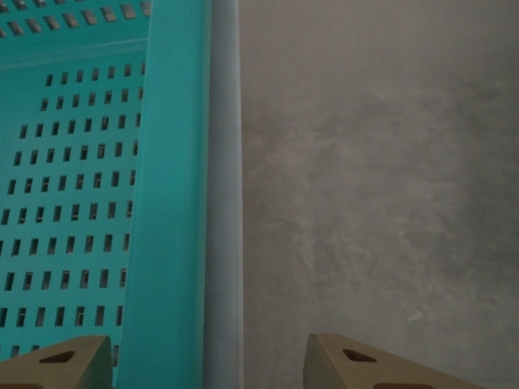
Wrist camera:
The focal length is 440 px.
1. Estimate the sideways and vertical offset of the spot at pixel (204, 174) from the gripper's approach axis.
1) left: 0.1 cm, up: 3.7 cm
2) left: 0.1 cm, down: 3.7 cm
1
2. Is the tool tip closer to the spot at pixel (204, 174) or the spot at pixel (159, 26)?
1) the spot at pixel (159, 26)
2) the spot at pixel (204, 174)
2
